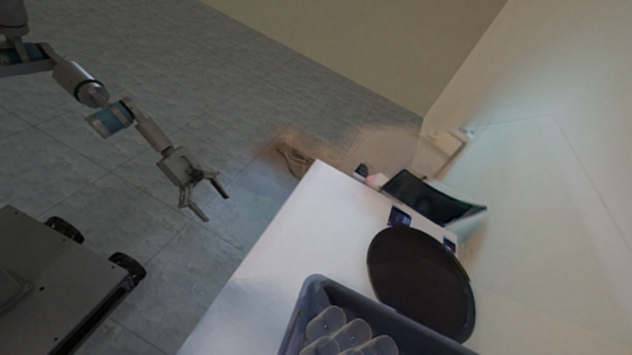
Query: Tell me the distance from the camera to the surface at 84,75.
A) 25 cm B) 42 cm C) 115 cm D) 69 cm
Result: D)
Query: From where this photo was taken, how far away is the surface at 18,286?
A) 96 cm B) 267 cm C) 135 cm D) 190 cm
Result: A)
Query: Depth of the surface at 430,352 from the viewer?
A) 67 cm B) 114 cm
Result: A)
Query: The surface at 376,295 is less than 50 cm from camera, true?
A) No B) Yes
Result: A)
